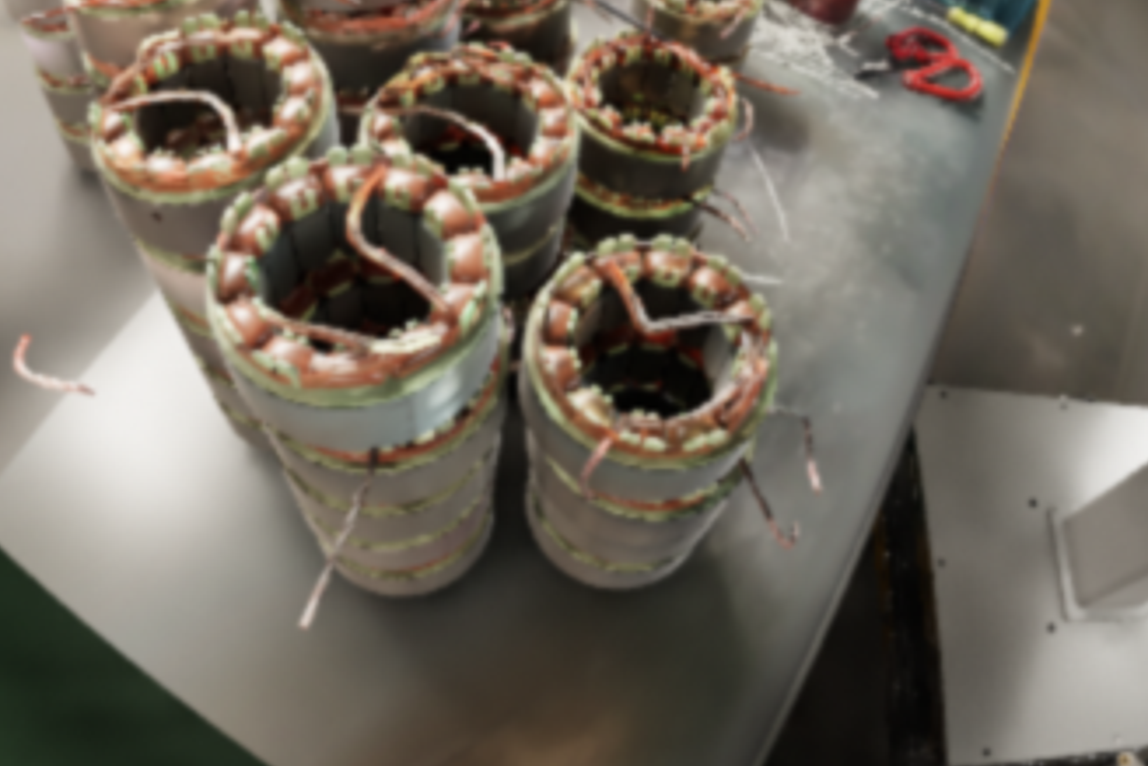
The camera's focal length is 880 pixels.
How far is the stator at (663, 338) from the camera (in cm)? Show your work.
True size ~ 12.6 cm
Endpoints: (659, 238), (671, 500)
Size in pixels = sqrt((671 - 659)**2 + (500 - 238)**2) = 262 px
Depth = focal length * true size / size in pixels = 880 * 12.6 / 262 = 42.3 cm
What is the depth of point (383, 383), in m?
0.315
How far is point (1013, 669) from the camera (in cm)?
102.3
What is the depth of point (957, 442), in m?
1.172
